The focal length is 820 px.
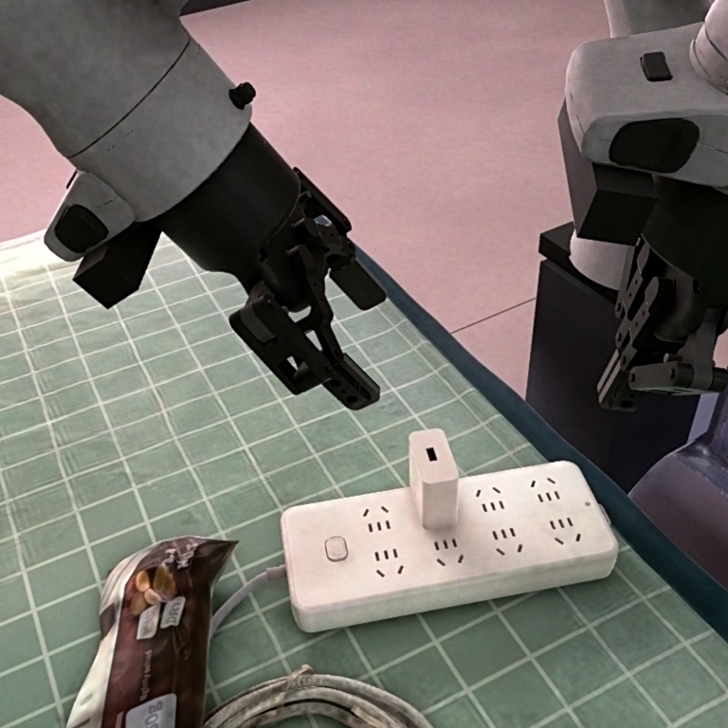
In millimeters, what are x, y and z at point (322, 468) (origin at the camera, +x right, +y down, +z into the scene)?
(-34, 85, 672)

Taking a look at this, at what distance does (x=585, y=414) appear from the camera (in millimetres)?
923

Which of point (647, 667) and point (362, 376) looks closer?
point (362, 376)

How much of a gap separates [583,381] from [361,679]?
1.580ft

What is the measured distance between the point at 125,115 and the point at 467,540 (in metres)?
0.36

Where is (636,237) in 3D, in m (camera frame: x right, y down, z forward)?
(0.113, -0.053, 0.342)

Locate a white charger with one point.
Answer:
(425, 469)

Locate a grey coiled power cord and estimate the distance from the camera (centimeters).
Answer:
[391,707], 50.6 centimeters

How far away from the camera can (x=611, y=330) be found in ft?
2.72

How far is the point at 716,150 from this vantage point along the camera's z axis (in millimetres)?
319

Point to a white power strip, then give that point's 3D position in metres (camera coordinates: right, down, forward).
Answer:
[363, 541], at (0.000, 0.124, 0.575)

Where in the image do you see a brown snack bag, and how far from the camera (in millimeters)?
[164,585], 552 millimeters

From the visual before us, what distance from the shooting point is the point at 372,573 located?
0.55 metres

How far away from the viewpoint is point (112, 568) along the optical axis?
23.50 inches

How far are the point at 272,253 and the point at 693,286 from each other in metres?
0.21

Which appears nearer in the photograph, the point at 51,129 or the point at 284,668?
the point at 51,129

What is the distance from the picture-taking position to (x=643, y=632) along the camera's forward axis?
0.55 m

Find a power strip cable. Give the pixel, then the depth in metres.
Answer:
[217,618], 0.561 metres

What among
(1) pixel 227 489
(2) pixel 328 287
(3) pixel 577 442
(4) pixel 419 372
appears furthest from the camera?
(3) pixel 577 442

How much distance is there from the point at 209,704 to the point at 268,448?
0.22m

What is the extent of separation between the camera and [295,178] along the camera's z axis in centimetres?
44.4

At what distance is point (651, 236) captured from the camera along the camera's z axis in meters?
0.38
